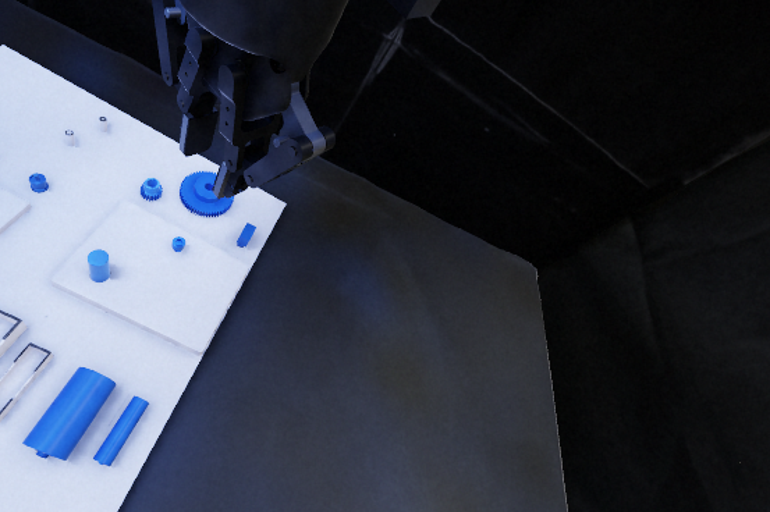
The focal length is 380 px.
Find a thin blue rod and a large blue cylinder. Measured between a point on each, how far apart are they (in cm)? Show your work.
Thin blue rod: at (124, 423), depth ≈ 30.9 cm
Large blue cylinder: at (85, 386), depth ≈ 29.6 cm
Offset in the image plane ≈ 4.3 cm
Depth offset = 30.9 − 29.6 = 1.3 cm
Distance = √(offset in the image plane² + depth offset²) = √(4.3² + 1.3²) = 4.5 cm
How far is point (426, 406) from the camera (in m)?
0.452
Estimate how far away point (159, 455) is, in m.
0.325
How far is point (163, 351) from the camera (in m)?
0.361
